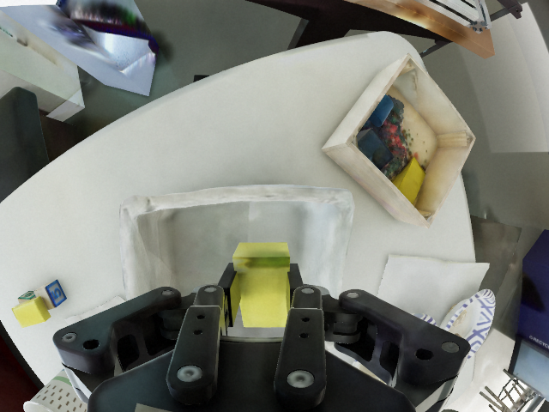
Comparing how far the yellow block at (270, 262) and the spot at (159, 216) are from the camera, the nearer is the yellow block at (270, 262).
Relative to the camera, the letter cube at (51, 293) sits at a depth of 223 mm.
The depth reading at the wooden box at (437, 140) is 294 mm.
